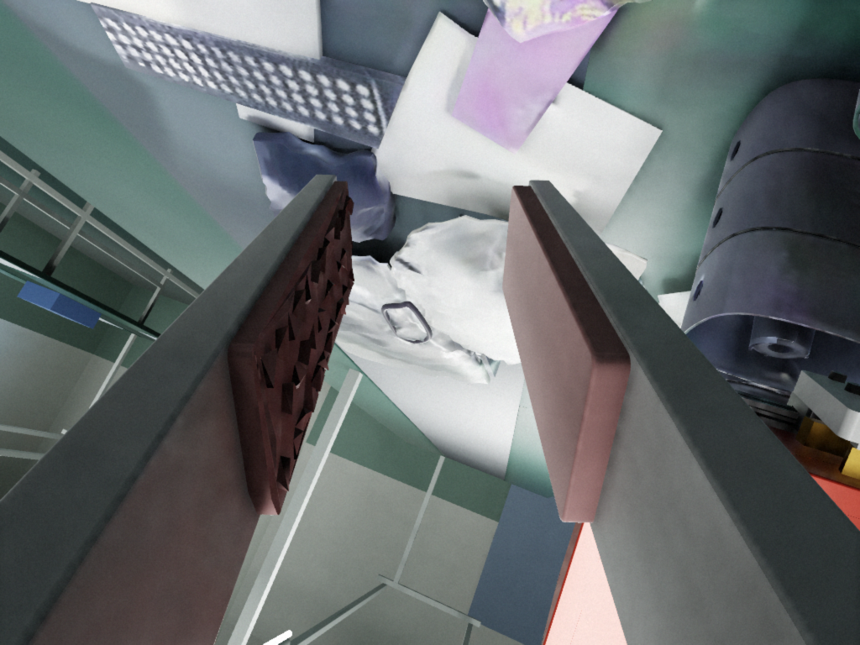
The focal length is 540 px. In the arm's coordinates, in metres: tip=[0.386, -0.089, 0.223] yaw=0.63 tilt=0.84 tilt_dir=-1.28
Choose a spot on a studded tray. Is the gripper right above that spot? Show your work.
Studded tray: pixel (216, 66)
Spot straight below the gripper: above the image
Error right in the image ≈ -0.263 m
Error up in the image ≈ -0.275 m
Image right, in the arm's axes = (cos(yaw), sin(yaw)) = (cos(0.63), sin(0.63)) = (0.808, 0.589)
Image up, in the arm's axes = (-sin(yaw), cos(yaw)) = (-0.589, 0.808)
Move = error right * image right + error up * image up = -0.263 * (0.808, 0.589) + (-0.275) * (-0.589, 0.808) = (-0.051, -0.377) m
New position = tip + move = (0.386, -0.089) + (-0.051, -0.377) = (0.335, -0.466) m
Length of the move = sqrt((-0.051)^2 + (-0.377)^2) = 0.380 m
Lined up (within 0.02 m)? 0.380 >= 0.02, so no
